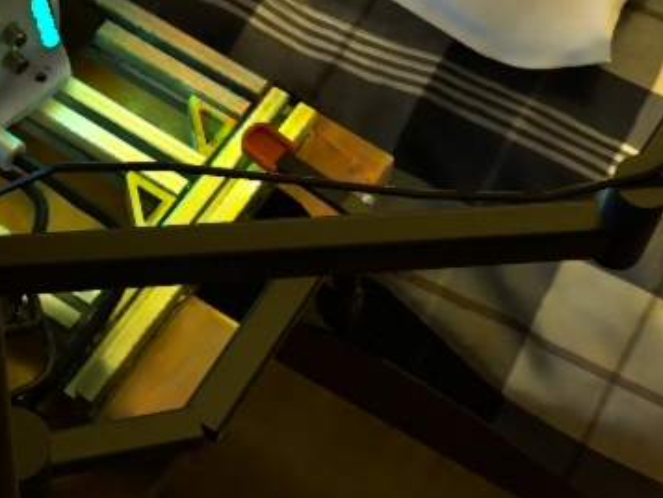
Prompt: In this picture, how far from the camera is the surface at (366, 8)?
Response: 1.59 metres.

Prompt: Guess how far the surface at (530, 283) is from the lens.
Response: 1.53 metres.

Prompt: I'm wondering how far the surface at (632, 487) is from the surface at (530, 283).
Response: 0.18 metres.

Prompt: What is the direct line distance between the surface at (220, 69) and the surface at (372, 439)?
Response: 0.79 metres.

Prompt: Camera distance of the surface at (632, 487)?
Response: 1.56 metres.

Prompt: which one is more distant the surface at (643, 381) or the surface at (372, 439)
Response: The surface at (372, 439).

